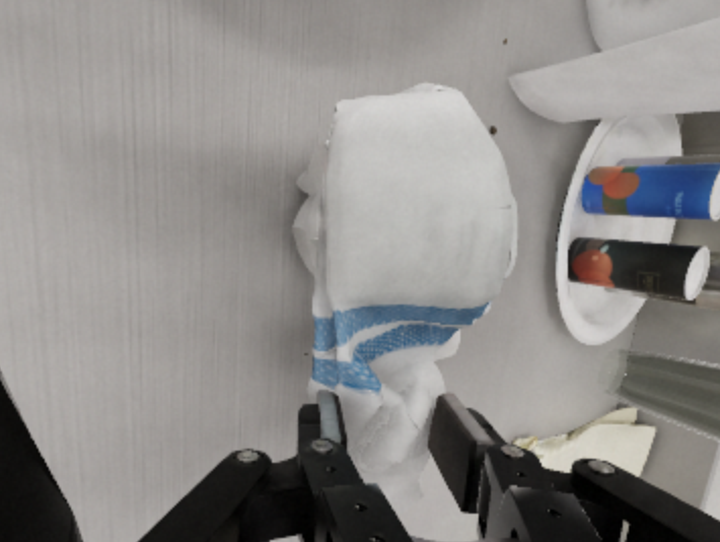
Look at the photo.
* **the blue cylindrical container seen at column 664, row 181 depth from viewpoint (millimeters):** 419
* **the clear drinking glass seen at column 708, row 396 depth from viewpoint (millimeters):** 490
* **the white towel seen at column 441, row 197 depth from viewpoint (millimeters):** 137
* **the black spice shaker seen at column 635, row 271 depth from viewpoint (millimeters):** 423
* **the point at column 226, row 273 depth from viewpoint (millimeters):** 237
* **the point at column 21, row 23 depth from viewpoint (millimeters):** 166
